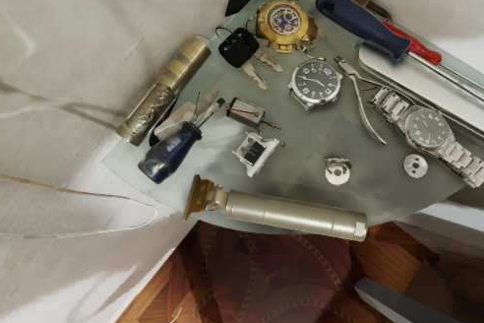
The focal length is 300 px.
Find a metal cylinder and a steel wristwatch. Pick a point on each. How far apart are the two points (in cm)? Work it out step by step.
Metal cylinder: pixel (238, 210), depth ~ 23.3 cm
Steel wristwatch: pixel (423, 136), depth ~ 25.9 cm
Difference in the image plane ~ 16.7 cm
Depth difference = 25.9 - 23.3 = 2.6 cm
Distance = sqrt(difference in the image plane**2 + depth difference**2) = sqrt(16.7**2 + 2.6**2) = 16.9 cm
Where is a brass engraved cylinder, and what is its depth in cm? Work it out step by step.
Location: (178, 73)
Opposite edges: (126, 139), (203, 43)
Size in the image = sqrt((203 - 126)**2 + (139 - 43)**2) = 123 px
Physical size ~ 10.6 cm
Distance from the camera = focal length * physical size / size in the image = 300 * 10.6 / 123 = 25.9 cm
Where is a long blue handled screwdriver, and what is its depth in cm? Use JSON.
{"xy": [364, 19], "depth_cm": 26.7}
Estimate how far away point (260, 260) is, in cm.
92.4
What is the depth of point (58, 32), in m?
0.16
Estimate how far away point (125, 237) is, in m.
0.47
